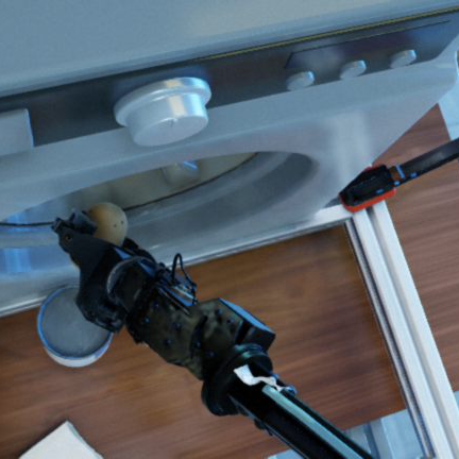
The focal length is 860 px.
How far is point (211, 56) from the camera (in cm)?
41.1
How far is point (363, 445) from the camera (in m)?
0.879
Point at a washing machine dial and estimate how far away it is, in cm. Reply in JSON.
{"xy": [166, 121], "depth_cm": 41.6}
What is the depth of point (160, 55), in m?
0.387
